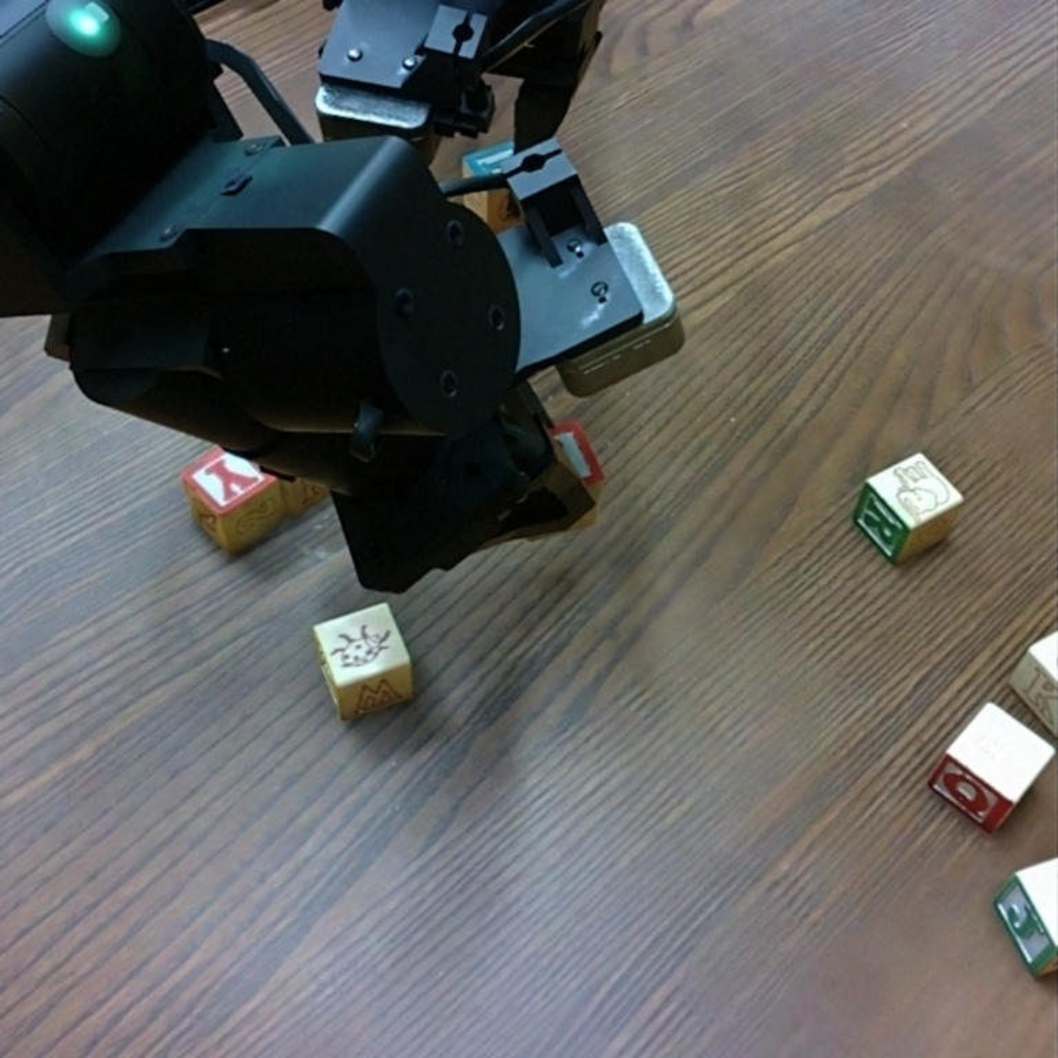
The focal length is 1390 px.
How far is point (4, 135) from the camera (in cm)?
32.0
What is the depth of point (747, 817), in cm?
53.6
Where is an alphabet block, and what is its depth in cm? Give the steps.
Pixel: (239, 499)
Opposite edges: (207, 456), (261, 537)
Size in the image = sqrt((261 - 207)^2 + (537 - 456)^2) = 97 px
Actual size ≈ 4.2 cm
Depth = focal length * actual size / size in the image = 1390 * 4.2 / 97 = 60.2 cm
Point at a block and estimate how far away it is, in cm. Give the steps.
Pixel: (1014, 763)
Opposite edges: (957, 808), (1022, 725)
Size in the image = sqrt((1022 - 957)^2 + (808 - 725)^2) = 105 px
Actual size ≈ 4.1 cm
Depth = focal length * actual size / size in the image = 1390 * 4.1 / 105 = 54.3 cm
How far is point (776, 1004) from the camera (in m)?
0.495
